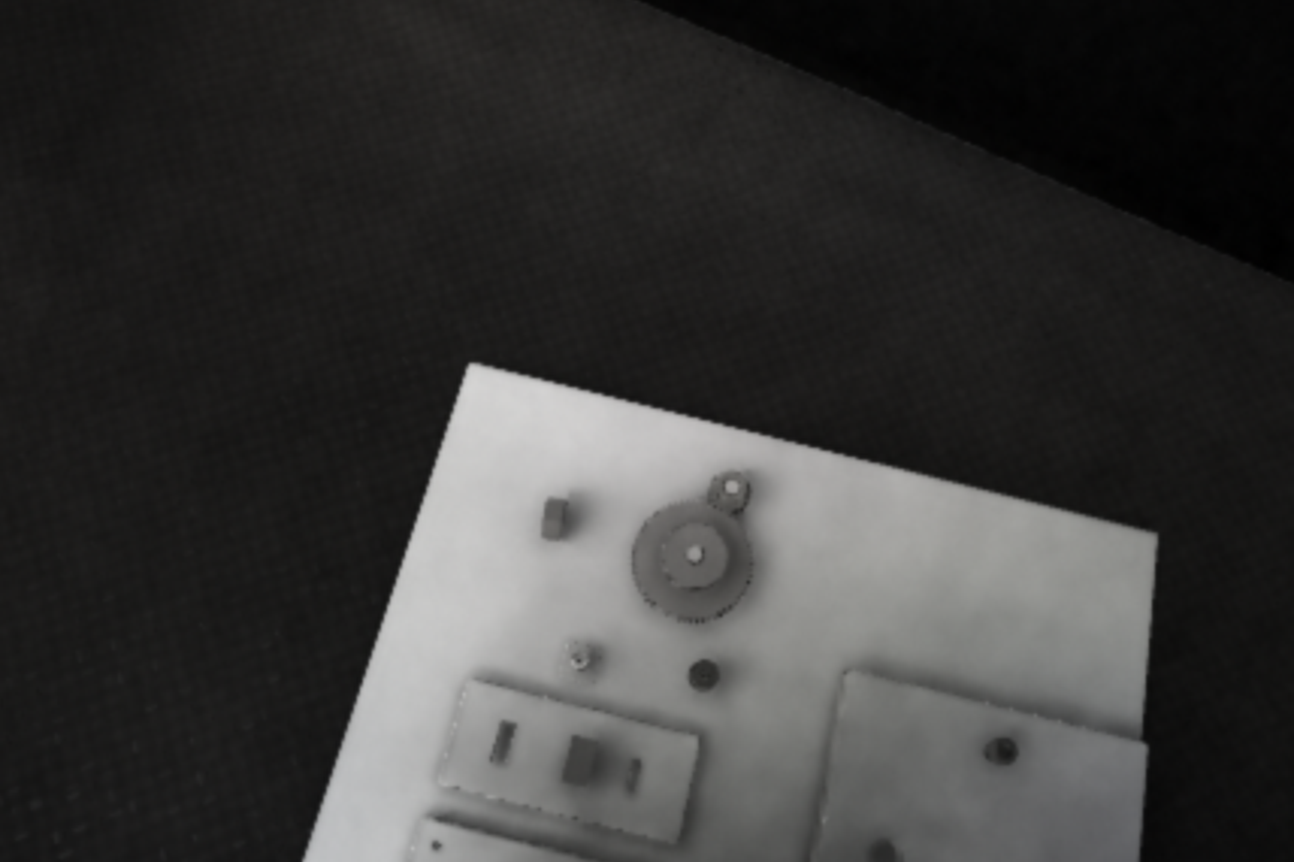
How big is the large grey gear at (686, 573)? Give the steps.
Physical span ≈ 6.2 cm
Opposite edges: (665, 616), (719, 508)
Span in pixels = √((719 − 665)² + (616 − 508)²) = 121 px
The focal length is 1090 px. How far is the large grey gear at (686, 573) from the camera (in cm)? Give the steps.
Depth = focal length × physical span ÷ span in pixels = 1090 × 6.2 ÷ 121 = 55.9 cm
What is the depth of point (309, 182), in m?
0.634
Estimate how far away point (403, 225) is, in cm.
62.9
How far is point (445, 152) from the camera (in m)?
0.647
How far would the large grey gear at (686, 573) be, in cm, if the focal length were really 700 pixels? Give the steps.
Depth = focal length × physical span ÷ span in pixels = 700 × 6.2 ÷ 121 = 35.9 cm
